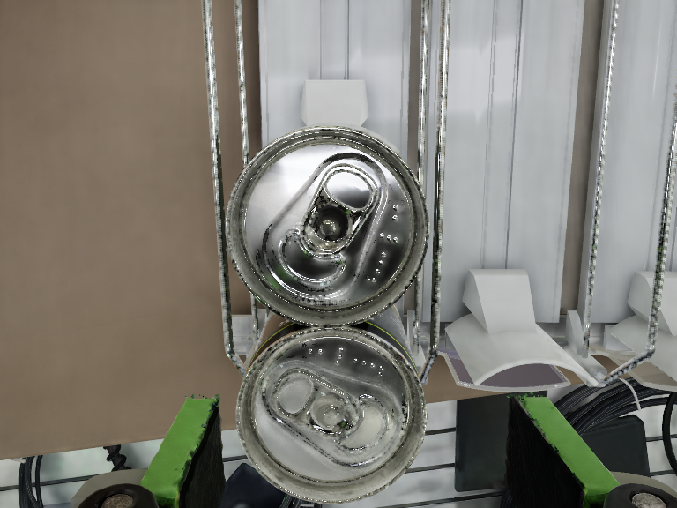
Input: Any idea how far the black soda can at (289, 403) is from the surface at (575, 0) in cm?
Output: 20.3 cm
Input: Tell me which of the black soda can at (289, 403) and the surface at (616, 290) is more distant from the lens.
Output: The surface at (616, 290)
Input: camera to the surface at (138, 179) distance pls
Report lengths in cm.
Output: 27.1 cm
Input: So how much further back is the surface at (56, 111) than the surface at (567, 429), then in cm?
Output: 15.0 cm
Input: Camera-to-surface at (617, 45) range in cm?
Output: 24.8 cm
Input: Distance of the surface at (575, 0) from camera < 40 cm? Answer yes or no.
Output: Yes
